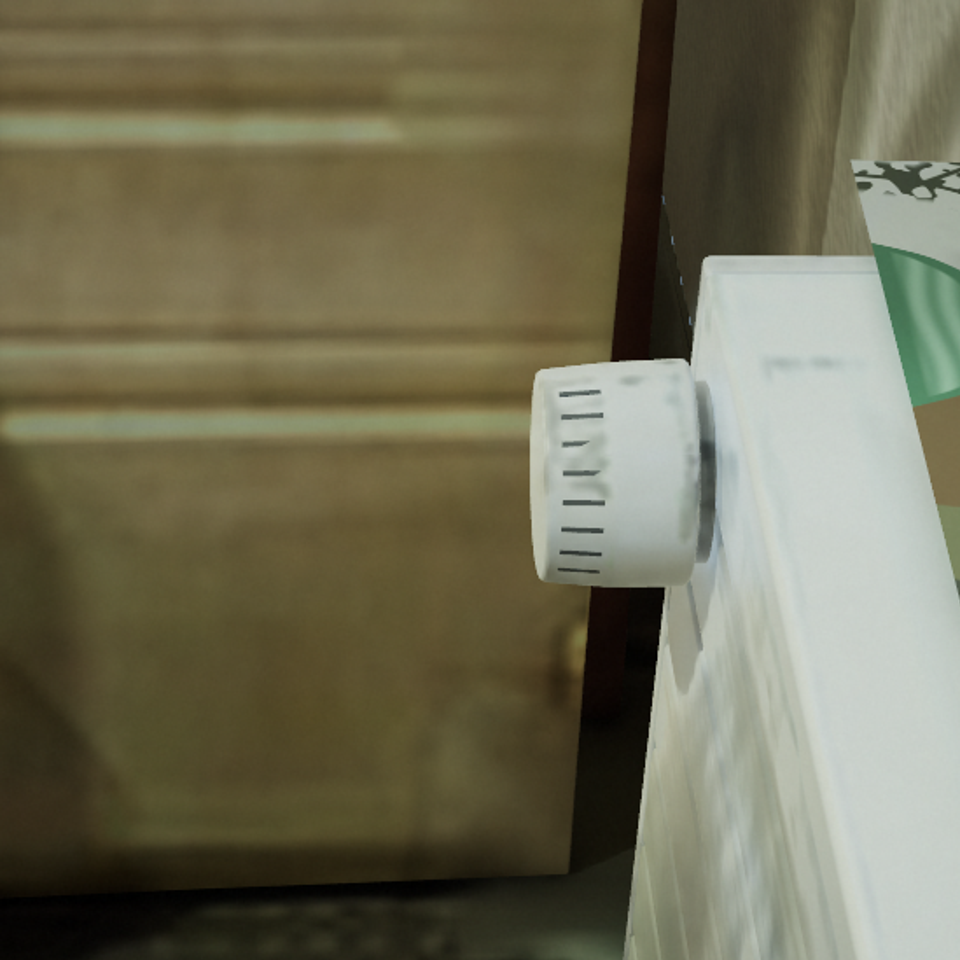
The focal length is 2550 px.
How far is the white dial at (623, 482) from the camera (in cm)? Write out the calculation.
Physical span: about 6.0 cm
Edge pixels: (623, 362), (623, 587)
Span in pixels = 587 - 362 = 225 px
Depth = focal length * physical span / span in pixels = 2550 * 6.0 / 225 = 68.0 cm
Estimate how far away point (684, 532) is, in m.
0.66
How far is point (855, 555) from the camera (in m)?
0.60
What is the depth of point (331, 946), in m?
1.30
